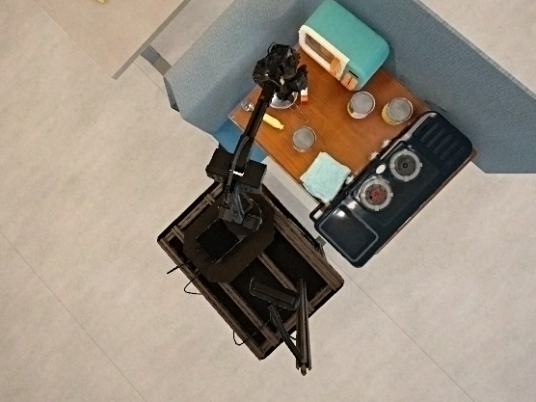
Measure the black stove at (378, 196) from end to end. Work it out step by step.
Physical size ≈ 46.5 cm
Opposite edges: (331, 244), (451, 124)
Apparent size = √((451 - 331)² + (244 - 124)²) = 170 px
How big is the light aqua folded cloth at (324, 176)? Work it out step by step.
Physical size ≈ 11.9 cm
Opposite edges: (312, 194), (335, 161)
Apparent size = √((335 - 312)² + (194 - 161)²) = 40 px
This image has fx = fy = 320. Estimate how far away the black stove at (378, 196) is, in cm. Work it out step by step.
Depth = focal length × physical size / apparent size = 320 × 46.5 / 170 = 87.5 cm
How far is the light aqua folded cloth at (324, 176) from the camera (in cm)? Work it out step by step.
Depth = focal length × physical size / apparent size = 320 × 11.9 / 40 = 95.2 cm
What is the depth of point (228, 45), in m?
0.897
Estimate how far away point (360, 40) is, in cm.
79.6
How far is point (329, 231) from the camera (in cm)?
91.7
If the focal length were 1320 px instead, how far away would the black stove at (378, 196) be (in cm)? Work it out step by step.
Depth = focal length × physical size / apparent size = 1320 × 46.5 / 170 = 361.1 cm
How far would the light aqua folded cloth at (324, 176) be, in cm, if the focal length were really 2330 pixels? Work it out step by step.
Depth = focal length × physical size / apparent size = 2330 × 11.9 / 40 = 693.2 cm
